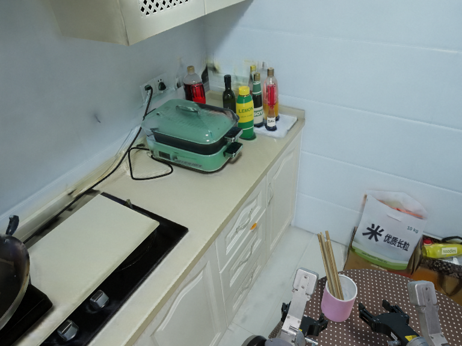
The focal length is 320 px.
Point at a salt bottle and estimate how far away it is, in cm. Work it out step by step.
Pixel: (271, 115)
Edges: (271, 105), (271, 129)
Apparent span = 129 − 105 = 24 px
Physical span ≈ 12.0 cm
Distance = focal length × physical span / apparent span = 320 × 12.0 / 24 = 160.0 cm
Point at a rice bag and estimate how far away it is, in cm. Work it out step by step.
Pixel: (387, 221)
Edges: (380, 265), (400, 192)
Apparent span = √((400 − 380)² + (265 − 192)²) = 76 px
Physical span ≈ 39.6 cm
Distance = focal length × physical span / apparent span = 320 × 39.6 / 76 = 166.7 cm
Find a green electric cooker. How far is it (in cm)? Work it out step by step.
Pixel: (184, 129)
Edges: (140, 124), (243, 146)
Apparent span = √((243 − 140)² + (146 − 124)²) = 105 px
Physical span ≈ 44.0 cm
Distance = focal length × physical span / apparent span = 320 × 44.0 / 105 = 134.1 cm
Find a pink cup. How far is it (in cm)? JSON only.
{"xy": [329, 307], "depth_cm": 88.7}
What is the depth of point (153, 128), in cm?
132.0
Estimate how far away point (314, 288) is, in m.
0.62
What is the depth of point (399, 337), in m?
0.66
